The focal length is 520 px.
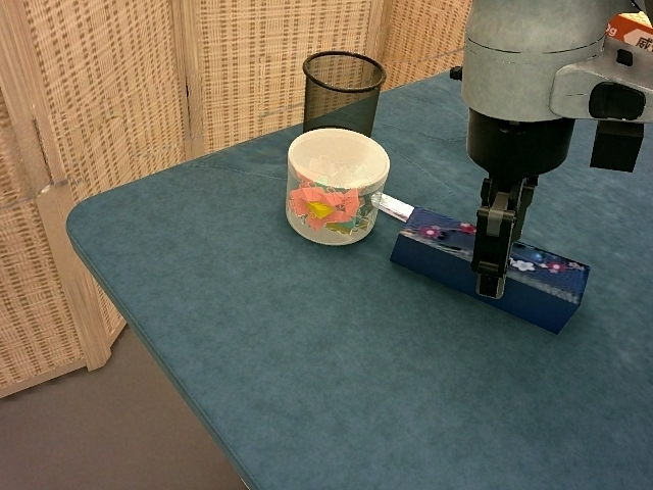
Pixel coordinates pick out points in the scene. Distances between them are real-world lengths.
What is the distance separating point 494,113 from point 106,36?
781mm

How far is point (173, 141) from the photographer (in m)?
1.278

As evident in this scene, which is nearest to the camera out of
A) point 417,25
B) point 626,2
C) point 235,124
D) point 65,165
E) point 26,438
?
point 626,2

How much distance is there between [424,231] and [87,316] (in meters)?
0.853

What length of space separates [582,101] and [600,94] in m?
0.011

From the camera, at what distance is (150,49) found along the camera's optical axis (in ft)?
3.472

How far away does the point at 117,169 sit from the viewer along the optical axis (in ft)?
3.442

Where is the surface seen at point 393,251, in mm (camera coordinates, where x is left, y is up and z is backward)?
(-63, -6, -492)

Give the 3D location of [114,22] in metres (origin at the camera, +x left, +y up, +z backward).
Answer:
(0.369, 0.387, -0.913)

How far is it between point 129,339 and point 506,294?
1.042 metres

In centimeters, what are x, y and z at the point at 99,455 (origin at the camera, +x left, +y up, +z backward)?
(46.1, -42.8, -106.5)

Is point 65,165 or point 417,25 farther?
point 417,25

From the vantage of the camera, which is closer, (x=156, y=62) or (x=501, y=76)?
(x=501, y=76)

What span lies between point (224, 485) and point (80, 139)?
0.715 metres

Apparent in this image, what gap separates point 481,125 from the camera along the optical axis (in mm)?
376

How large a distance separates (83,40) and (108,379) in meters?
0.728

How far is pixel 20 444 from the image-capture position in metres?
1.064

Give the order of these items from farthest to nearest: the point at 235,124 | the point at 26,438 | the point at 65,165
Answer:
1. the point at 235,124
2. the point at 26,438
3. the point at 65,165

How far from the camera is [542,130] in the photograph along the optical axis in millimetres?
356

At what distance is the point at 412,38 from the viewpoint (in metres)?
1.836

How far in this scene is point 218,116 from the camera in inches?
53.63

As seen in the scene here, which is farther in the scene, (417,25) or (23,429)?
(417,25)

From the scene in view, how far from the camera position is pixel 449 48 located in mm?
1766
